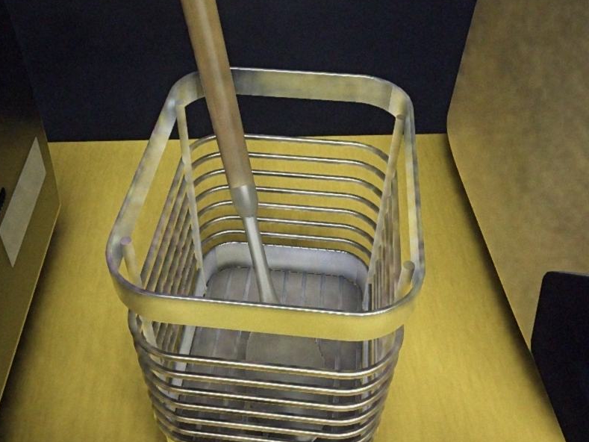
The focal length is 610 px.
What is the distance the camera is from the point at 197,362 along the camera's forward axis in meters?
0.15

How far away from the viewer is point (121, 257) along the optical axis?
153 millimetres

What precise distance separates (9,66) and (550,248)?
0.642 feet

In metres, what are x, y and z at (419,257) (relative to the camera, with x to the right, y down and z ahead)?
(0.030, 0.009, 0.145)

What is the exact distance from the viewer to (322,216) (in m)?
0.30

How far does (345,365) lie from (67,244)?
5.72 inches

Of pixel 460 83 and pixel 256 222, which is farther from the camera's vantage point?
pixel 460 83

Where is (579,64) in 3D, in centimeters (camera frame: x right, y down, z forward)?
(8.9, -4.9, 19.7)

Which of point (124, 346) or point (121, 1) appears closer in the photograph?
point (124, 346)

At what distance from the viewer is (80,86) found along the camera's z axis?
1.569ft

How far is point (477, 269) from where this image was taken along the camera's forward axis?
0.927 ft

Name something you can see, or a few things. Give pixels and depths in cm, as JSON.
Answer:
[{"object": "silver wire basket", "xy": [334, 321], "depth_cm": 13.4}, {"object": "wooden handled utensil", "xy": [227, 128], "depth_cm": 19.4}]

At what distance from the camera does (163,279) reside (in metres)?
0.19

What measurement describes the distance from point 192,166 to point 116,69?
11.37 inches

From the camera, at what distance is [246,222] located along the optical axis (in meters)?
0.20

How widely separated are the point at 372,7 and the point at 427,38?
0.06 metres

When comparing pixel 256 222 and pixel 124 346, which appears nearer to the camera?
pixel 256 222

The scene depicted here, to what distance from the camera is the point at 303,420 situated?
0.17 m
